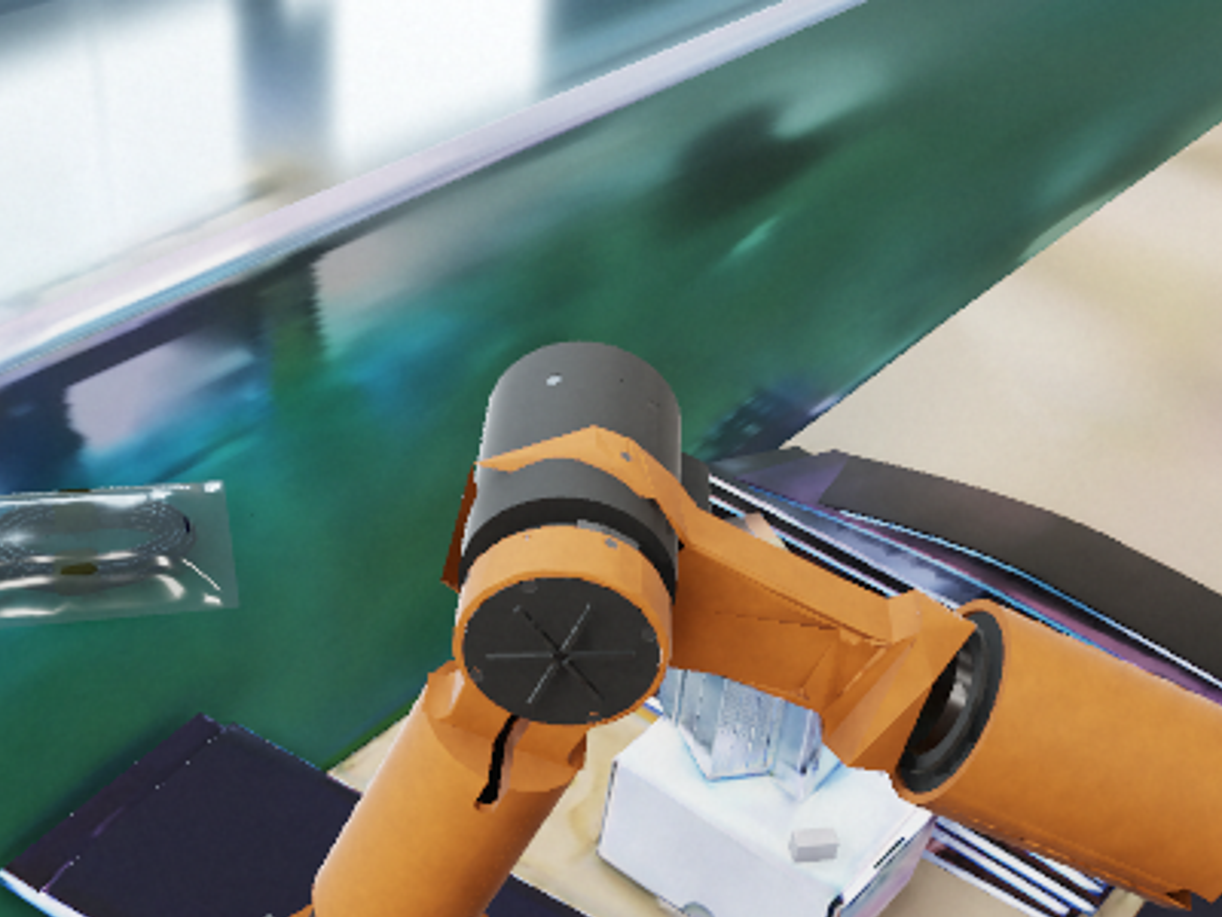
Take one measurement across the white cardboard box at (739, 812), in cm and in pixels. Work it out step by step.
Real span ~ 14.3 cm
Edges: (632, 741), (882, 908)
Apparent span = sqrt((882 - 632)**2 + (908 - 741)**2) = 301 px
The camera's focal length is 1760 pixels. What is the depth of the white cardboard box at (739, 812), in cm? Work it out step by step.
Depth = focal length * real span / apparent span = 1760 * 14.3 / 301 = 83.6 cm
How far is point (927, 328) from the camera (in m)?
1.317
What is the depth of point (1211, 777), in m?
0.476
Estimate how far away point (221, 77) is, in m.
1.462
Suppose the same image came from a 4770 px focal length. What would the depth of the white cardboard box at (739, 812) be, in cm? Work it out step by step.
Depth = focal length * real span / apparent span = 4770 * 14.3 / 301 = 226.6 cm
